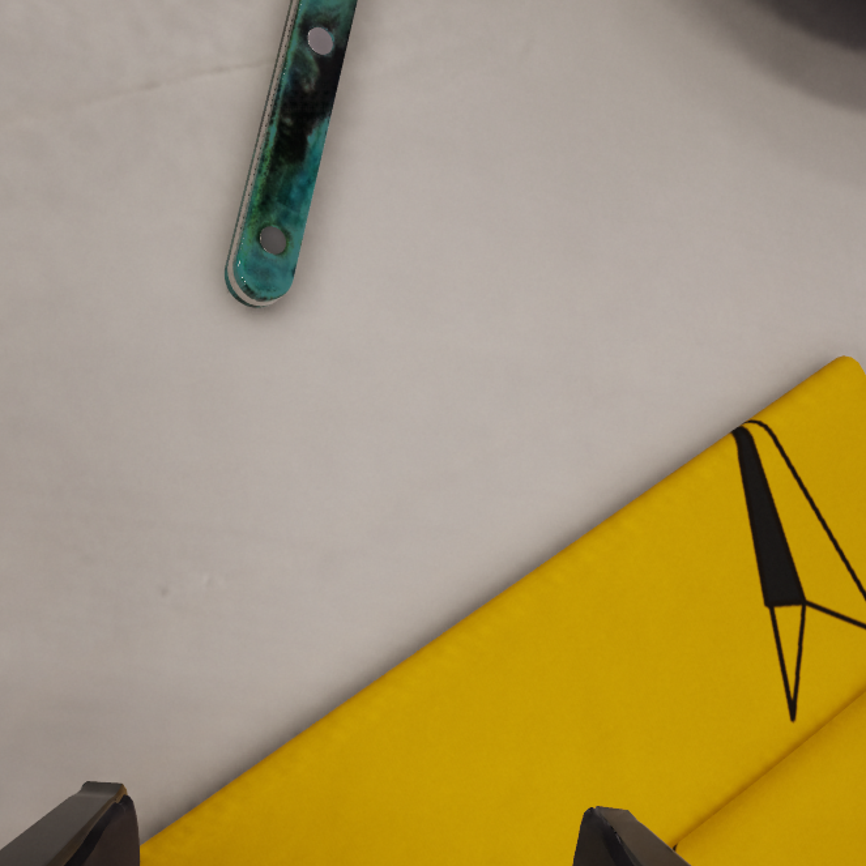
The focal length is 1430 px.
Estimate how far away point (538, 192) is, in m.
0.334
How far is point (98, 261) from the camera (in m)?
0.281
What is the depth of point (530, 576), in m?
0.312
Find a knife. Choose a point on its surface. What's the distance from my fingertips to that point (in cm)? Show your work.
Where the fingertips would meet: at (358, 787), depth ≈ 14.0 cm
Knife: at (282, 186), depth ≈ 29.3 cm
Ahead = object depth - fingertip depth = 29.3 - 14.0 = 15.3 cm
Right of the fingertips ≈ -1.7 cm
Down from the fingertips ≈ -10.6 cm
Straight-line distance = √(ahead² + right² + down²) = √(15.3² + (-1.7)² + (-10.6)²) = 18.7 cm
